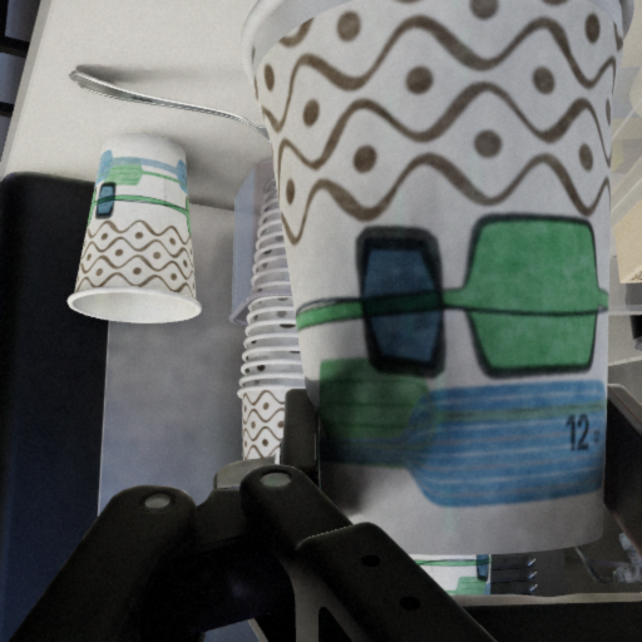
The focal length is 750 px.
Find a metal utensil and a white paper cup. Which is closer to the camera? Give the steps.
Metal utensil: pixel (117, 94), depth ≈ 43.5 cm
White paper cup: pixel (115, 248), depth ≈ 47.8 cm
Compare the depths: 43.5 < 47.8
Answer: metal utensil
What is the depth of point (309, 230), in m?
0.150
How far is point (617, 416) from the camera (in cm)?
15.1
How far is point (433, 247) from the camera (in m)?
0.134
